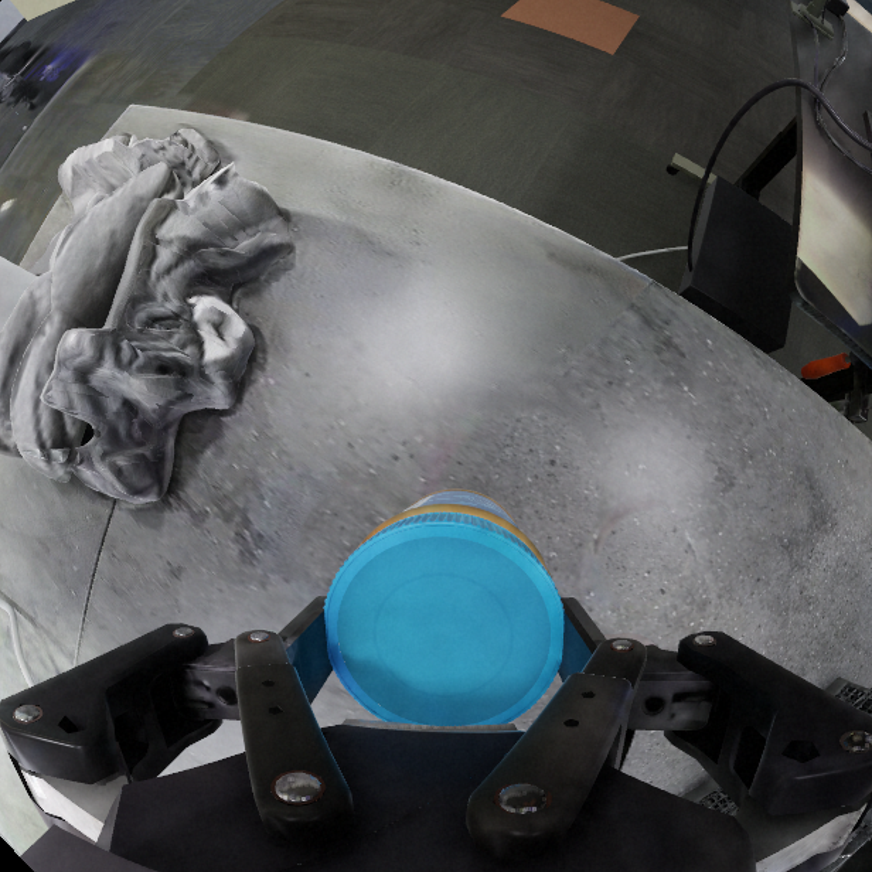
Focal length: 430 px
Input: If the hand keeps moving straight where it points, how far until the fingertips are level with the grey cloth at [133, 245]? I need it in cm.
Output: 8.5 cm
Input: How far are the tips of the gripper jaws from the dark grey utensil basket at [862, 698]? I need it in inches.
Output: 16.7 in
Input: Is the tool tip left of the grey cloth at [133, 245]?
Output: nope
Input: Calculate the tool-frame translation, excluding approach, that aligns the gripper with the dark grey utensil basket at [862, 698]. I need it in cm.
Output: right by 37.2 cm, down by 18.1 cm
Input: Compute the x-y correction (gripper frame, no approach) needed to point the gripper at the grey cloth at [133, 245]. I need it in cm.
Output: left by 24.2 cm, up by 20.6 cm
